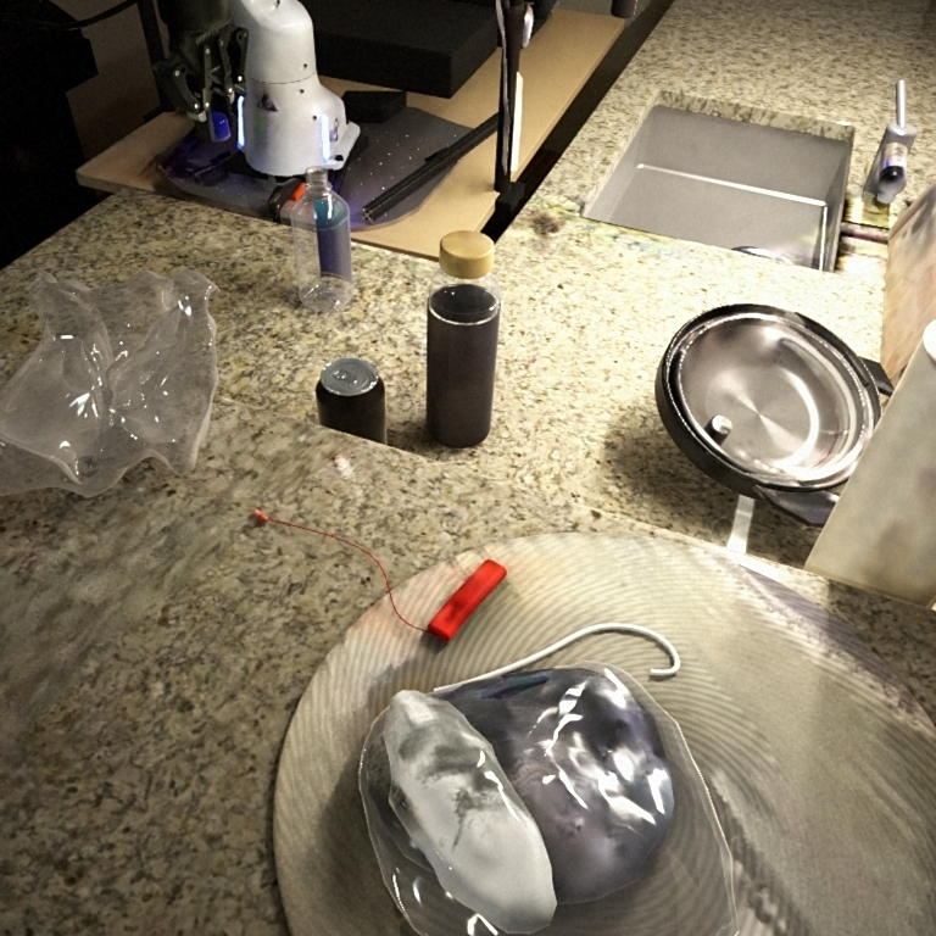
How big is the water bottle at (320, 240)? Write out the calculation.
Physical size ≈ 17.5 cm
Endpoints: (316, 165), (325, 311)
Size in the image = √((325 − 316)² + (311 − 165)²) = 146 px
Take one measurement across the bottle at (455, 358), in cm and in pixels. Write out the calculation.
Physical size ≈ 6.9 cm
Endpoints: (426, 358), (495, 358)
Size in the image = 495 − 426 = 69 px
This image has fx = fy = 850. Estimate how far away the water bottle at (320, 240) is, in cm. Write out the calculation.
Distance = focal length × physical size ÷ size in the image = 850 × 17.5 ÷ 146 = 101.9 cm
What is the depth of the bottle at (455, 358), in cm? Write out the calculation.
Distance = focal length × physical size ÷ size in the image = 850 × 6.9 ÷ 69 = 85.0 cm
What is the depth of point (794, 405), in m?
0.903
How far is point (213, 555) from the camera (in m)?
0.647
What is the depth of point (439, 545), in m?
0.663
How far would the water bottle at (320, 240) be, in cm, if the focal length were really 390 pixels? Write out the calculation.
Distance = focal length × physical size ÷ size in the image = 390 × 17.5 ÷ 146 = 46.7 cm
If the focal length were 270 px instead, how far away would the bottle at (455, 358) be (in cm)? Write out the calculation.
Distance = focal length × physical size ÷ size in the image = 270 × 6.9 ÷ 69 = 27.0 cm
